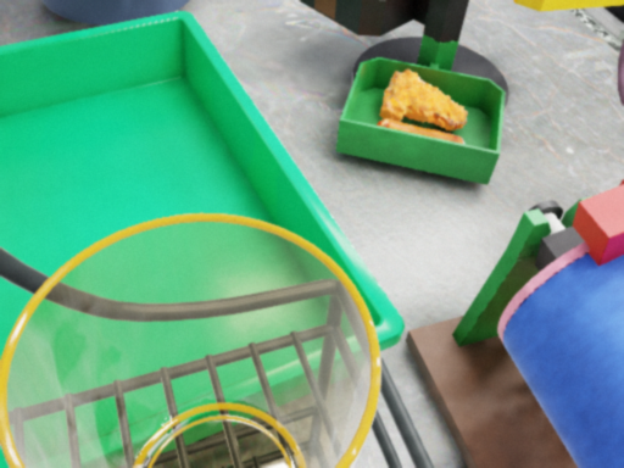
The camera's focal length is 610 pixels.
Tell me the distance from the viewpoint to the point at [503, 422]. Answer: Approximately 36.4 cm.
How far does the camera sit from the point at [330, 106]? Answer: Approximately 57.2 cm.
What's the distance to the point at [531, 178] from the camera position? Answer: Approximately 52.5 cm.
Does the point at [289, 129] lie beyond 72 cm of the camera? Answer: Nope.
